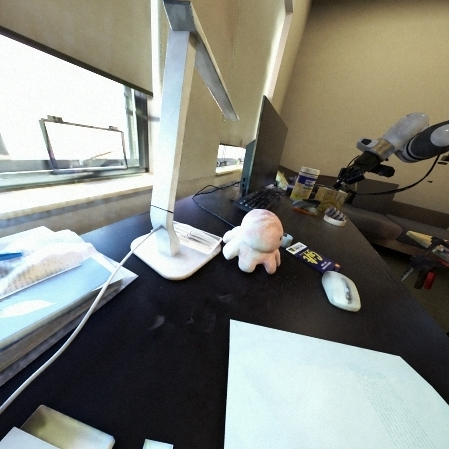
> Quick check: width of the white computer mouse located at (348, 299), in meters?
0.069
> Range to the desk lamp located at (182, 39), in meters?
0.240
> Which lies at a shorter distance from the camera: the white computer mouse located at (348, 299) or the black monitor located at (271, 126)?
white computer mouse
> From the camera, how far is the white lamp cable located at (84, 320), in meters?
0.176
